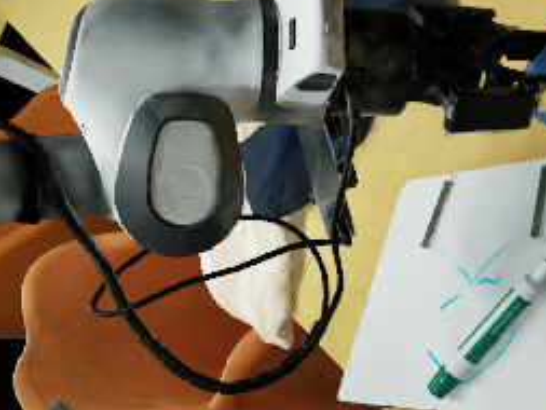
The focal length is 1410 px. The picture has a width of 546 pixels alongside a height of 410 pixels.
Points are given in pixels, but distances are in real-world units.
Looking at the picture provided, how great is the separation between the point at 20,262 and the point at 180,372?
6.020ft

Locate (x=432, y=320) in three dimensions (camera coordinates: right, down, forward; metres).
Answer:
(0.124, 0.090, 1.121)

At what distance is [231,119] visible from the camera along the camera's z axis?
0.934 metres

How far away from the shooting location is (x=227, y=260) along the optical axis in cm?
147.5

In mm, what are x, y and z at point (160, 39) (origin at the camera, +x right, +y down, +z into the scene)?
(-73, -108, 920)

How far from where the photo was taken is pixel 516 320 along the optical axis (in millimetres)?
1025

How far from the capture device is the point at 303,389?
1.598 metres

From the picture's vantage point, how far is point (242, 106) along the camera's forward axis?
0.946 meters

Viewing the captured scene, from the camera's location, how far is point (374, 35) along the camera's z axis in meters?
0.951

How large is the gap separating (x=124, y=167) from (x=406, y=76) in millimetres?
199

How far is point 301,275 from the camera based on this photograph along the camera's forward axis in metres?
1.372

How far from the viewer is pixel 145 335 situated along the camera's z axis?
39.74 inches

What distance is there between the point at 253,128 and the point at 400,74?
574 millimetres
